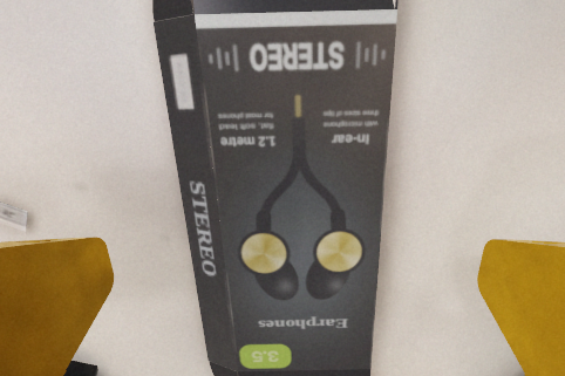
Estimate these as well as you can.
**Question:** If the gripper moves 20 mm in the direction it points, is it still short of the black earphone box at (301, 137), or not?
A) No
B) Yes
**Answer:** B

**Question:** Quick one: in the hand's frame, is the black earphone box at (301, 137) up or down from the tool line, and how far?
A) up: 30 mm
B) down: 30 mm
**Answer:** A

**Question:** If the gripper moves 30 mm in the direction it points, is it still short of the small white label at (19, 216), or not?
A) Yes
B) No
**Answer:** A

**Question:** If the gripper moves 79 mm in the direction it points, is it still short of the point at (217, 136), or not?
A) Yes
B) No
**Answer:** B

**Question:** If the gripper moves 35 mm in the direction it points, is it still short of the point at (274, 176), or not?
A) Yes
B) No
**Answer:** A

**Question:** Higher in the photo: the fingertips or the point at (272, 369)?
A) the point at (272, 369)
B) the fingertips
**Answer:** B

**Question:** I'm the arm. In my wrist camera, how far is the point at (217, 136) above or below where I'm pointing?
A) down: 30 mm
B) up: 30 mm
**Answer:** B

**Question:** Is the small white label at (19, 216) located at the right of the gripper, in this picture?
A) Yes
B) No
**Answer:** B

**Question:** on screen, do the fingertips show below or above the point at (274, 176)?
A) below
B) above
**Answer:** A

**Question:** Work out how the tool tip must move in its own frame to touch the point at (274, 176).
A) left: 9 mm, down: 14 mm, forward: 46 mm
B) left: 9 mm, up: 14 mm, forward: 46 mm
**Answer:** B

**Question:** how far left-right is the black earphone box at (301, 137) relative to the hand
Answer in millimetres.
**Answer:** right: 2 mm

